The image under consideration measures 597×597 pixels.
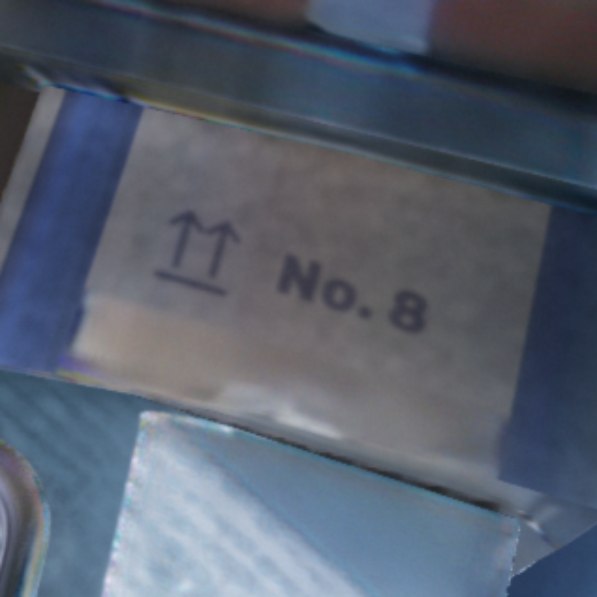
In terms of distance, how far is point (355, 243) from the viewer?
2.034 ft

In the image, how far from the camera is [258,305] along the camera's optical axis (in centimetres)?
60.3

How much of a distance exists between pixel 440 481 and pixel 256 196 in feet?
0.411

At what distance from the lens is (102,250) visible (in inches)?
23.59

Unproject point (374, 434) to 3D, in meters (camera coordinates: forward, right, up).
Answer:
(0.597, 0.027, -0.048)

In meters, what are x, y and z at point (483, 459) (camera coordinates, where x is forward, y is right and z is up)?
(0.604, 0.066, -0.057)

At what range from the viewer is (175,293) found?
599 millimetres

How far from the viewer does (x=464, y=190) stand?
638 mm

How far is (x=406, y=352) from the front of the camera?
61.0cm

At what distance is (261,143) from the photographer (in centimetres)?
62.7

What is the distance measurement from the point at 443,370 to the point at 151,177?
129 mm

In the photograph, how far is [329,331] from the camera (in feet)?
1.987

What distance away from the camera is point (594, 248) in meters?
0.642

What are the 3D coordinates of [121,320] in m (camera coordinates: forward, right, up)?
(0.591, -0.064, -0.008)
